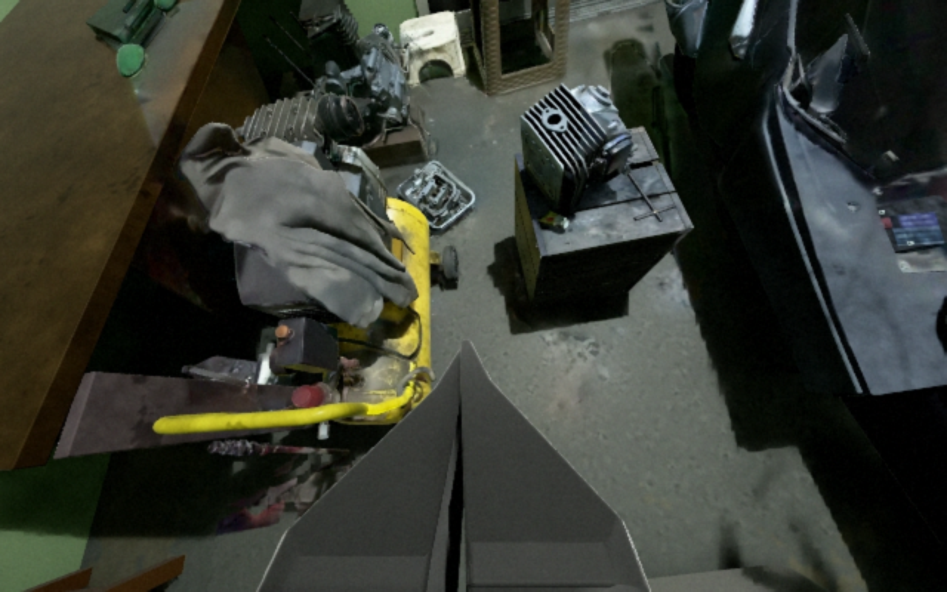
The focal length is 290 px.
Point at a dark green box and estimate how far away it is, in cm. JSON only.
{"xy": [133, 24], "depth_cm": 54.5}
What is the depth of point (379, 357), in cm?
58.5
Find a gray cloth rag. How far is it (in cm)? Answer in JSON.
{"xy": [321, 255], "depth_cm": 40.1}
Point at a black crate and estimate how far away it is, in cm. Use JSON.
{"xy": [564, 255], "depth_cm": 56.7}
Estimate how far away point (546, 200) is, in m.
0.60
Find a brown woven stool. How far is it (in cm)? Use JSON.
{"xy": [491, 77], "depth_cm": 114.4}
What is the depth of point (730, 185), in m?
0.65
